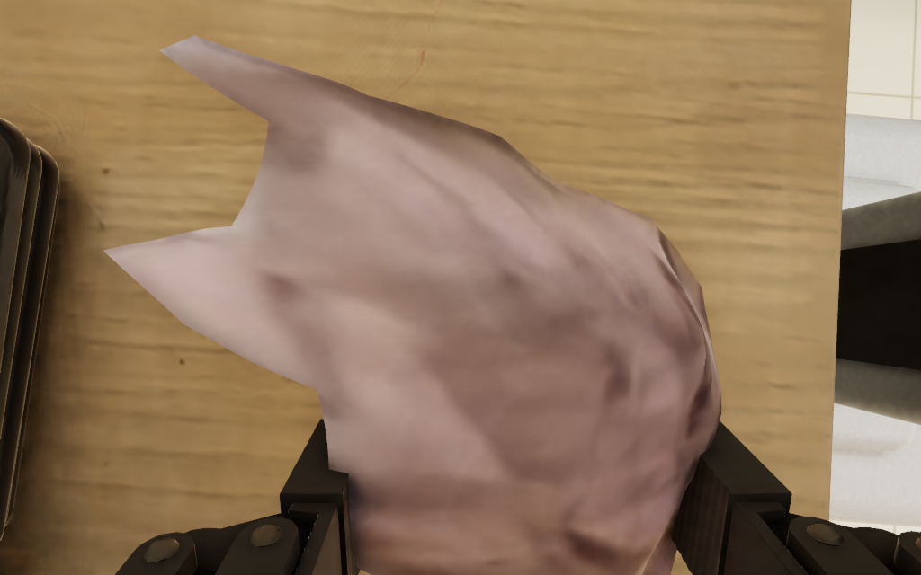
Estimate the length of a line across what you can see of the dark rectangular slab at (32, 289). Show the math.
Physical span ~ 9.3 cm
Edge pixels: (4, 531), (48, 152)
Span in pixels = sqrt((48 - 4)**2 + (531 - 152)**2) = 382 px
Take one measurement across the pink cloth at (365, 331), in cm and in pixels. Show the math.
Physical span ~ 9.3 cm
Edge pixels: (110, 248), (711, 444)
Span in pixels = sqrt((711 - 110)**2 + (444 - 248)**2) = 632 px
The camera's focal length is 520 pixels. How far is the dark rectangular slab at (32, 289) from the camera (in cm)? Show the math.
Distance from the camera = focal length * physical span / span in pixels = 520 * 9.3 / 382 = 12.7 cm
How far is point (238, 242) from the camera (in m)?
0.068
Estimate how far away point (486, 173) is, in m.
0.065
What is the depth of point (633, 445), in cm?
6.4
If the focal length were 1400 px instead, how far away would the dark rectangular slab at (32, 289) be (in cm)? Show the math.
Distance from the camera = focal length * physical span / span in pixels = 1400 * 9.3 / 382 = 34.1 cm
